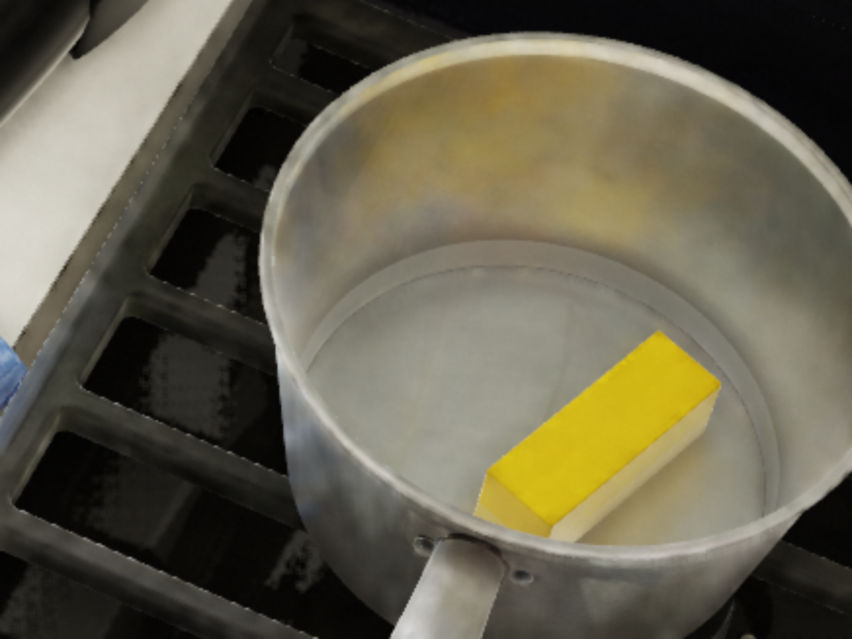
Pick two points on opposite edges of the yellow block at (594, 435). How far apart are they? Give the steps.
Physical span ≈ 3.1 cm
Endpoints: (568, 404), (632, 480)
Span in pixels = √((632 − 568)² + (480 − 404)²) = 99 px
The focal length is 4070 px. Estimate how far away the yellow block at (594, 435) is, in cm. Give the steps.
Depth = focal length × physical span ÷ span in pixels = 4070 × 3.1 ÷ 99 = 127.4 cm
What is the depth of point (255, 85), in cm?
136.0
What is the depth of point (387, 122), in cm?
125.4
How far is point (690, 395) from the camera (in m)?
1.262
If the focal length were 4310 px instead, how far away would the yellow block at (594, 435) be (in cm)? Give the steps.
Depth = focal length × physical span ÷ span in pixels = 4310 × 3.1 ÷ 99 = 135.0 cm
